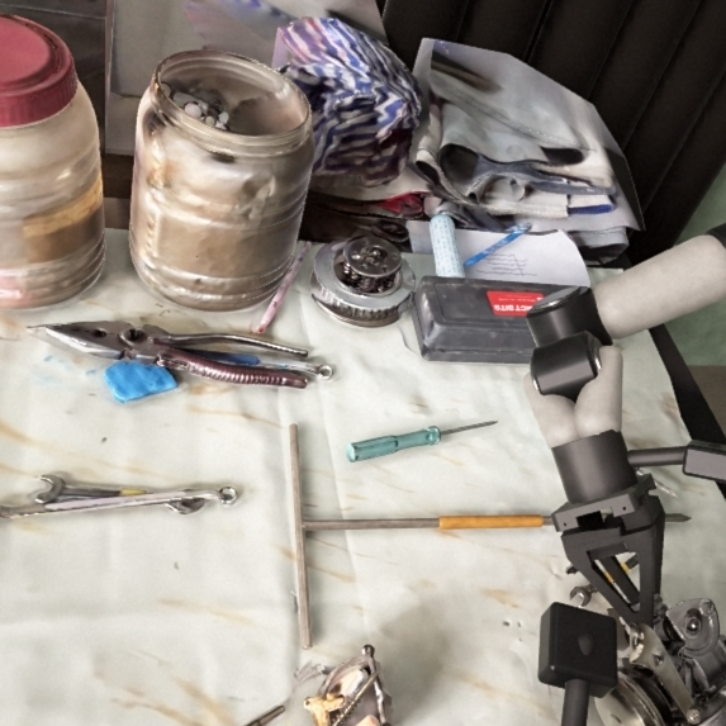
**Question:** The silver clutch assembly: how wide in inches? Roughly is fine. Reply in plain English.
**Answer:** From the image, the width of the silver clutch assembly is estimated at 4 in.

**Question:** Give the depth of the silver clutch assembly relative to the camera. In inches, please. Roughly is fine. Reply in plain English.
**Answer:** From where the picture was taken, the silver clutch assembly is about 32 in away.

